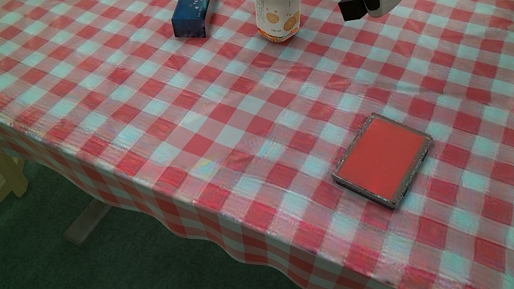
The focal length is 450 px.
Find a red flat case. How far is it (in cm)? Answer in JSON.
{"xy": [374, 152], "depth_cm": 55.8}
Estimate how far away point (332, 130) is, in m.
0.601
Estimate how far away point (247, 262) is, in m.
0.626
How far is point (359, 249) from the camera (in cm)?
49.2
